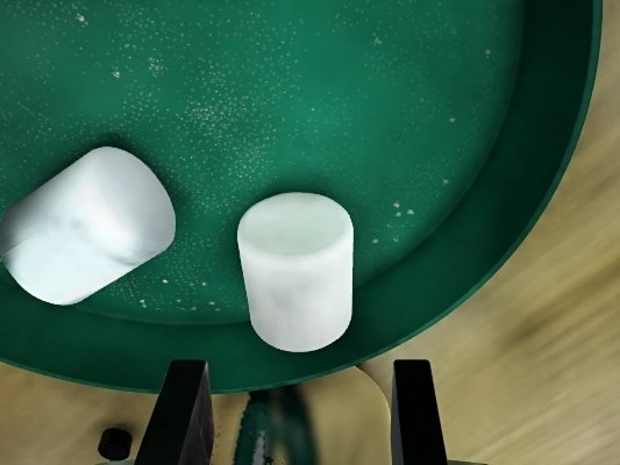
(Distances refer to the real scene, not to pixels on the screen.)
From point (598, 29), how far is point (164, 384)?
0.349 ft

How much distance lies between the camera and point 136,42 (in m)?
0.15

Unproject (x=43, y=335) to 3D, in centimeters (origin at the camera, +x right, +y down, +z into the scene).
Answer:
(-7.4, 2.9, 19.9)

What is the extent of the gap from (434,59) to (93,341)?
12.2 cm

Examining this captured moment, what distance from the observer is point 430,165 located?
0.569 feet

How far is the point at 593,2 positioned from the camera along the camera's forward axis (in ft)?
0.42

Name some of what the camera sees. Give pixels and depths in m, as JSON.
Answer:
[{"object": "white marshmallow", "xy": [118, 220], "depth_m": 0.153}, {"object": "small black cylinder", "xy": [114, 444], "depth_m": 0.241}]

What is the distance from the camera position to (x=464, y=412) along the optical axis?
241 millimetres

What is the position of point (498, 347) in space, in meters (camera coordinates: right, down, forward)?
(0.060, 0.036, 0.221)

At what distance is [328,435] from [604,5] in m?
0.13

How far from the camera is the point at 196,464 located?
130mm

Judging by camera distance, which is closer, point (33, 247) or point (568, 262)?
point (33, 247)

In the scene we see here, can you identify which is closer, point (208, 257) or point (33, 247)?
point (33, 247)

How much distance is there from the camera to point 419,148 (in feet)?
0.56

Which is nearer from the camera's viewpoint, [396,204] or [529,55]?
[529,55]

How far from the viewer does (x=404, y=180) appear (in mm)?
176

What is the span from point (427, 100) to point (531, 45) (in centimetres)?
2.6

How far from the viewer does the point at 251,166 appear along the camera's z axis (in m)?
0.17
